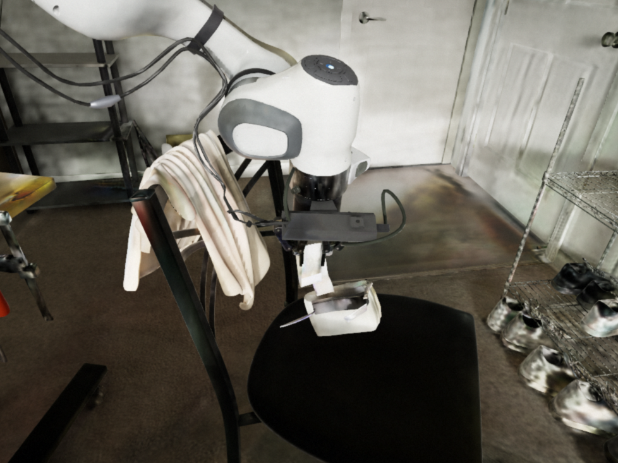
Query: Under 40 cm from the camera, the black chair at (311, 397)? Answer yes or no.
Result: No.
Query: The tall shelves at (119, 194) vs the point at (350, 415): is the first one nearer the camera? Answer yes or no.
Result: No.
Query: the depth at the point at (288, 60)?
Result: Estimated at 58.8 cm.
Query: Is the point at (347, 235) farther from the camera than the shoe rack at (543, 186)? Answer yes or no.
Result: No.
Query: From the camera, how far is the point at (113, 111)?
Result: Around 209.0 cm.
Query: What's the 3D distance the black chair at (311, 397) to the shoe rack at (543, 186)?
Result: approx 109.8 cm
